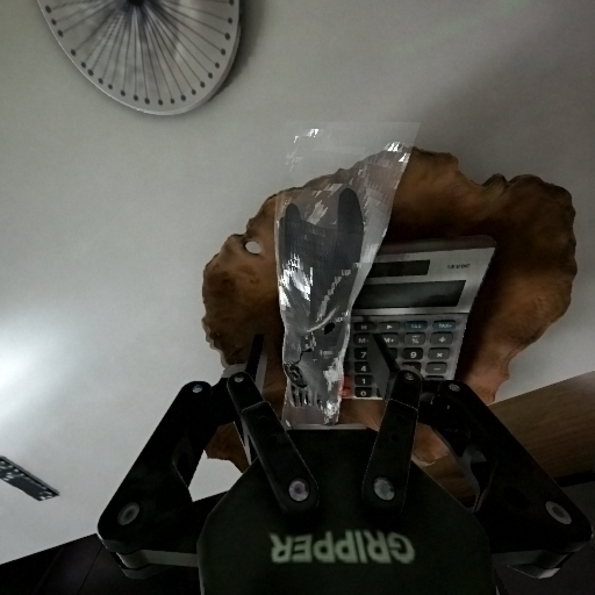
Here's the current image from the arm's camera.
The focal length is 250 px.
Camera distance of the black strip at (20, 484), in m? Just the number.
0.314

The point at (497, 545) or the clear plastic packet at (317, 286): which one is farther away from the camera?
clear plastic packet at (317, 286)

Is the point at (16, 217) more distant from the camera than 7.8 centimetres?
Yep

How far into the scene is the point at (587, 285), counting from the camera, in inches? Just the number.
8.4

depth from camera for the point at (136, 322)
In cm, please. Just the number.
22.0

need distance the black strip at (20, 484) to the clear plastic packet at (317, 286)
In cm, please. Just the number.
46.6

